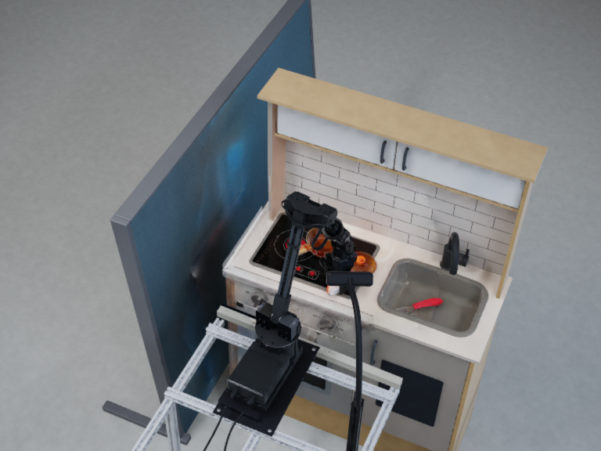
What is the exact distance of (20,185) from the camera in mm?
3543

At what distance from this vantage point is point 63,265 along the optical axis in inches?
129.43

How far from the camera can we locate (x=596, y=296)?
3.249 metres

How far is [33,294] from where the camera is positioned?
3202 mm

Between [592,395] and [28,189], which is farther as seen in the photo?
[28,189]

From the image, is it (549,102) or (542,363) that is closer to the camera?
(542,363)

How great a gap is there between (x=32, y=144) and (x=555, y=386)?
205.5 cm

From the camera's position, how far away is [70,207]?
3.474 m

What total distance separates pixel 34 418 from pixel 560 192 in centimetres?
197.1

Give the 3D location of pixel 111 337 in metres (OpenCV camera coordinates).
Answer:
(-0.588, 0.350, 3.089)

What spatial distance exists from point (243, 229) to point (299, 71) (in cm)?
50.6

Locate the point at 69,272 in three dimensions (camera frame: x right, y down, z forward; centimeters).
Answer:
(-76.2, 15.3, 326.9)

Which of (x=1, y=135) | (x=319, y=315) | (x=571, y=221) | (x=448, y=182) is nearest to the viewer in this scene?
(x=448, y=182)

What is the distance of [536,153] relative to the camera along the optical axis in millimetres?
2122

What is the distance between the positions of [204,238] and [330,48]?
5.663 ft

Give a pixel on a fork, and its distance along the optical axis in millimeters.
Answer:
(420, 305), 2443 millimeters

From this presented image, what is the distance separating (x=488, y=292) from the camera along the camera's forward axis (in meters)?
2.417

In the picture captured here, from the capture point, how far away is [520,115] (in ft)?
12.700
